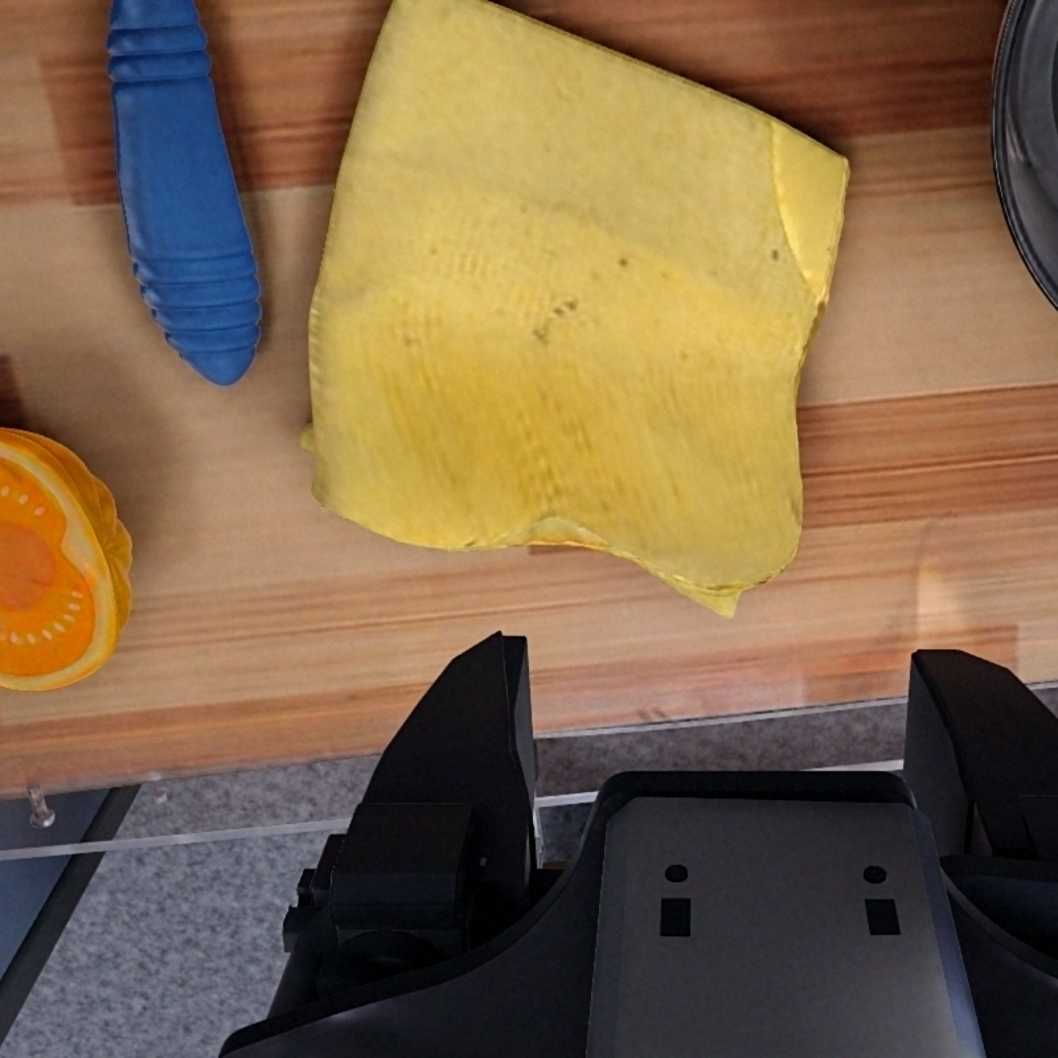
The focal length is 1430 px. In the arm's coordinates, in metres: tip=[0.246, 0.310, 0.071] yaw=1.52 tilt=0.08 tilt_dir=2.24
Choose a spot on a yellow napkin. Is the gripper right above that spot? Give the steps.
Yellow napkin: pixel (607, 349)
Where the gripper would land: (678, 439)
Gap right in the image ≈ -0.015 m
Gap up in the image ≈ 0.017 m
Image right, in the arm's axes = (cos(yaw), sin(yaw)) = (cos(1.52), sin(1.52)) = (0.051, 0.999)
Image up, in the arm's axes = (-sin(yaw), cos(yaw)) = (-0.999, 0.051)
Move = gap right × image right + gap up × image up = -0.015 × (0.051, 0.999) + 0.017 × (-0.999, 0.051) = (-0.018, -0.014) m
New position = tip + move = (0.246, 0.310) + (-0.018, -0.014) = (0.228, 0.296) m
Distance to move = √((-0.018)² + (-0.014)²) = 0.023 m
Lined up (within 0.02 m)? 0.023 ≥ 0.02, so no
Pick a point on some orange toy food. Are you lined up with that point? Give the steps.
Orange toy food: pixel (7, 530)
Where the gripper would land: (678, 439)
Gap right in the image ≈ -0.141 m
Gap up in the image ≈ -0.013 m
Image right, in the arm's axes = (cos(yaw), sin(yaw)) = (cos(1.52), sin(1.52)) = (0.051, 0.999)
Image up, in the arm's axes = (-sin(yaw), cos(yaw)) = (-0.999, 0.051)
Move = gap right × image right + gap up × image up = -0.141 × (0.051, 0.999) + (-0.013) × (-0.999, 0.051) = (0.006, -0.142) m
New position = tip + move = (0.246, 0.310) + (0.006, -0.142) = (0.252, 0.168) m
Distance to move = √(0.006² + (-0.142)²) = 0.142 m
Lined up (within 0.02 m)? 0.142 ≥ 0.02, so no
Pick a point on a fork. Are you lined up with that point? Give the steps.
Fork: pixel (169, 162)
Where the gripper would land: (678, 439)
Gap right in the image ≈ -0.101 m
Gap up in the image ≈ 0.059 m
Image right, in the arm's axes = (cos(yaw), sin(yaw)) = (cos(1.52), sin(1.52)) = (0.051, 0.999)
Image up, in the arm's axes = (-sin(yaw), cos(yaw)) = (-0.999, 0.051)
Move = gap right × image right + gap up × image up = -0.101 × (0.051, 0.999) + 0.059 × (-0.999, 0.051) = (-0.064, -0.098) m
New position = tip + move = (0.246, 0.310) + (-0.064, -0.098) = (0.182, 0.212) m
Distance to move = √((-0.064)² + (-0.098)²) = 0.117 m
Lined up (within 0.02 m)? 0.117 ≥ 0.02, so no
